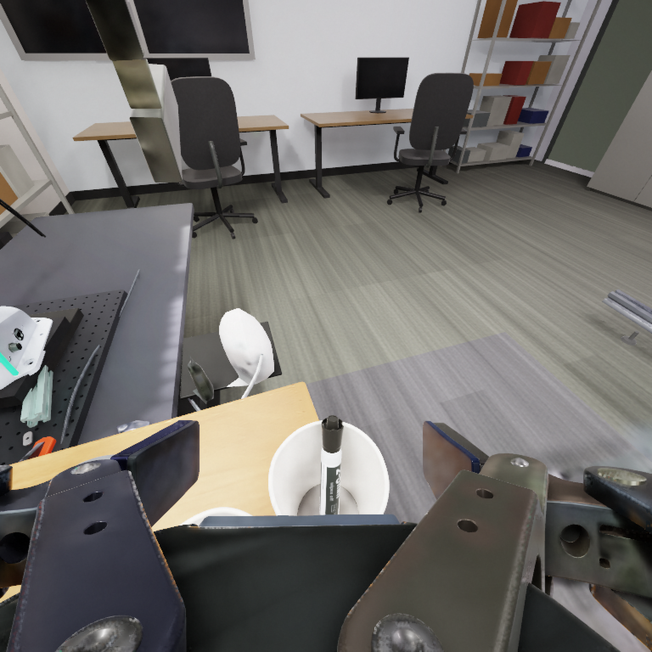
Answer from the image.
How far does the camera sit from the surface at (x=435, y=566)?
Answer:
around 3.2 cm
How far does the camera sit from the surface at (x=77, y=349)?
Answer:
around 61.1 cm
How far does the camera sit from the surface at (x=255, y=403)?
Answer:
around 39.2 cm
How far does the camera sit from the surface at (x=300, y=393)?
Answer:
around 40.3 cm
